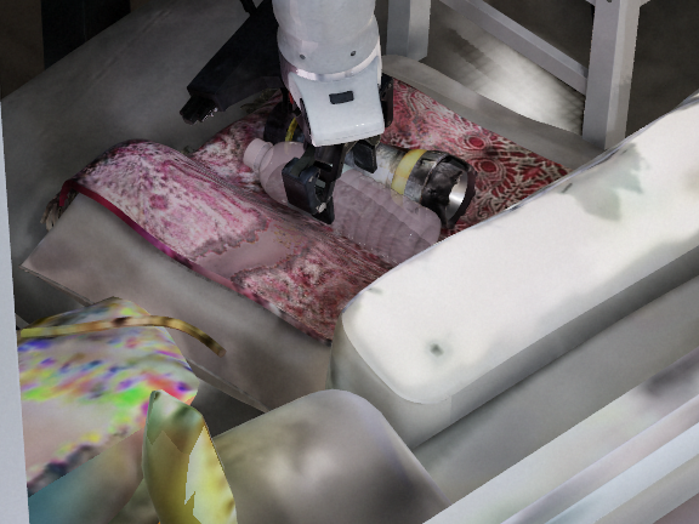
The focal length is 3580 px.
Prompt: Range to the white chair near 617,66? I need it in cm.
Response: Roughly 330 cm.

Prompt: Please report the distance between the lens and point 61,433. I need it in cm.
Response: Roughly 261 cm.

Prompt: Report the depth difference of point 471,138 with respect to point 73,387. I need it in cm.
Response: Roughly 68 cm.

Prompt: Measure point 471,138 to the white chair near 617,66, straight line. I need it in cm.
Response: Roughly 15 cm.

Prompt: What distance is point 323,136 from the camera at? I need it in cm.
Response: Roughly 306 cm.

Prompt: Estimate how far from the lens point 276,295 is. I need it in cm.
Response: Roughly 313 cm.

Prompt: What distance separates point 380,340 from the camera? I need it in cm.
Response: Roughly 276 cm.

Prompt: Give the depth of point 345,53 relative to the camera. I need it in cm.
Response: Roughly 305 cm.

